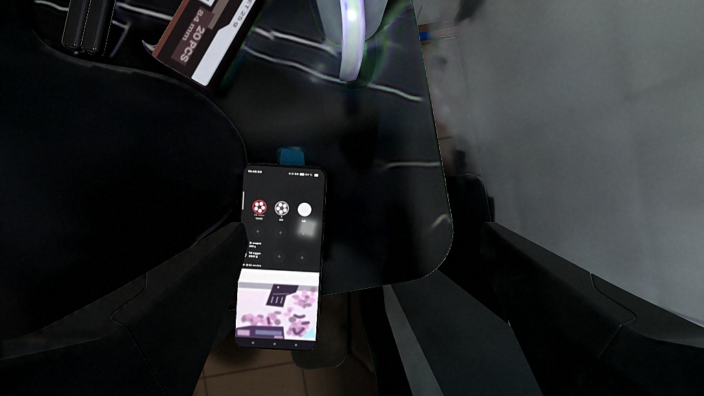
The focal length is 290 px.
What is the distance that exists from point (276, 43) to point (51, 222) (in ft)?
0.796

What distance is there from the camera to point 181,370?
0.073 meters

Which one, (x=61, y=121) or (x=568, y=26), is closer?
(x=61, y=121)

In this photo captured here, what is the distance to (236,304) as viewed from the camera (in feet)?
0.859

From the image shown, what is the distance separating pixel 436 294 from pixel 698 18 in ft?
1.704

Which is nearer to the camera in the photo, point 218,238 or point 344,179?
point 218,238

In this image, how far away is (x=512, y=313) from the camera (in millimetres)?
88

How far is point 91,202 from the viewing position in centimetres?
24.5

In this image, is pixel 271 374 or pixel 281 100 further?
pixel 271 374

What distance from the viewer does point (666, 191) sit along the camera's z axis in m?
0.387

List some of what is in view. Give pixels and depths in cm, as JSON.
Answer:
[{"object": "small brown box", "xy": [191, 49], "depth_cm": 24.6}, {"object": "black smartphone", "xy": [265, 297], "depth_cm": 25.3}]

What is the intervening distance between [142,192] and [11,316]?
0.520 ft

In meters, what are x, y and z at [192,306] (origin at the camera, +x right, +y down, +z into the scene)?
(-0.042, 0.028, 0.076)

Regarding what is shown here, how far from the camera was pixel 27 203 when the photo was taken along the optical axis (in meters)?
0.234

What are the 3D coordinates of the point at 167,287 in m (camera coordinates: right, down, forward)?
(-0.043, 0.021, 0.067)

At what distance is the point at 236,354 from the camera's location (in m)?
0.902

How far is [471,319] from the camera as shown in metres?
0.457

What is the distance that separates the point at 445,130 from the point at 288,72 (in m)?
0.745
